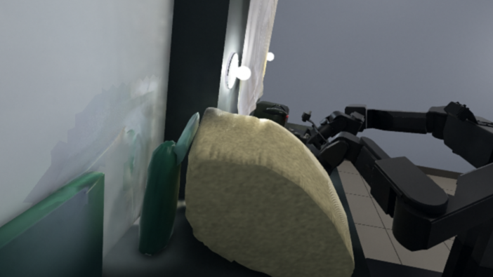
| the large beige fuzzy block physical width | 35.2cm |
| measured distance the dark green elongated container at (158, 173) to the white hanging cloth at (266, 5) | 61.7cm |
| more distant: the dark green elongated container at (158, 173) or the white hanging cloth | the white hanging cloth |
